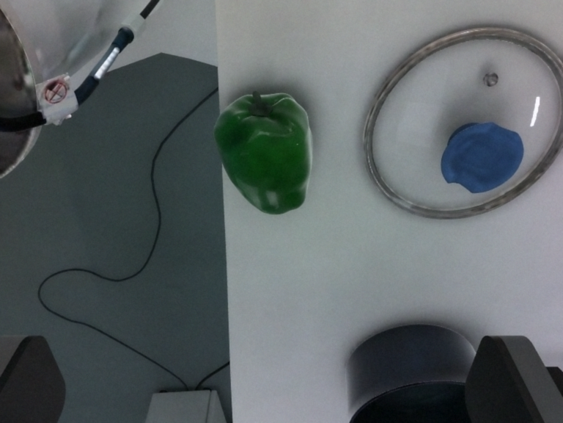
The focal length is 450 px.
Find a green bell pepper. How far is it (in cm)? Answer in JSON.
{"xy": [269, 175], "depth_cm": 33.2}
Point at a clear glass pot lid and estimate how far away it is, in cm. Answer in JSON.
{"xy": [490, 119], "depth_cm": 35.6}
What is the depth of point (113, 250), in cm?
143.1
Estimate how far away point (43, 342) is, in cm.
8.8
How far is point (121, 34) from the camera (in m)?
0.499
